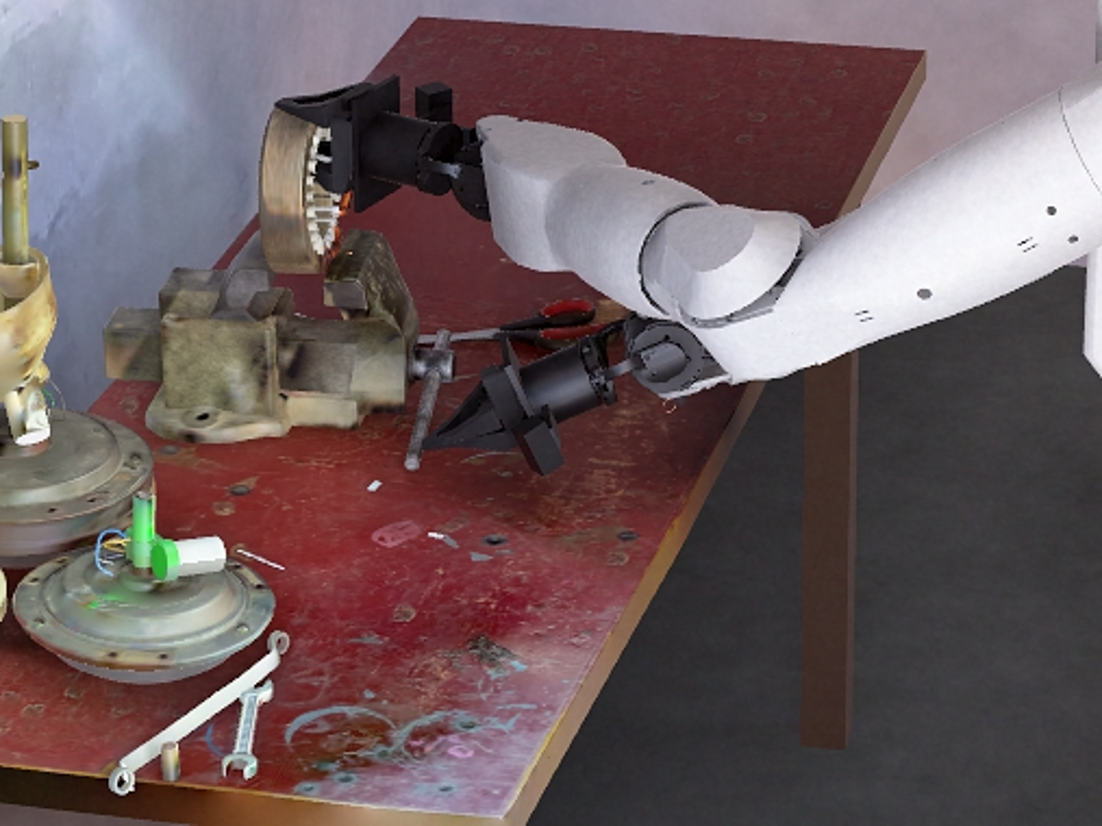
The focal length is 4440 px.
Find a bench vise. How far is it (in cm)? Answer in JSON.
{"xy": [198, 348], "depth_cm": 385.1}
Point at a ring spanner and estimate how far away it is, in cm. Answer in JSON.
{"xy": [198, 711], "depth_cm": 340.7}
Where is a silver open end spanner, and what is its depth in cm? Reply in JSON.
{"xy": [246, 764], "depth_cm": 334.8}
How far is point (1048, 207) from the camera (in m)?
3.13
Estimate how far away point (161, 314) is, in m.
3.86
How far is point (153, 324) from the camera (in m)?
3.89
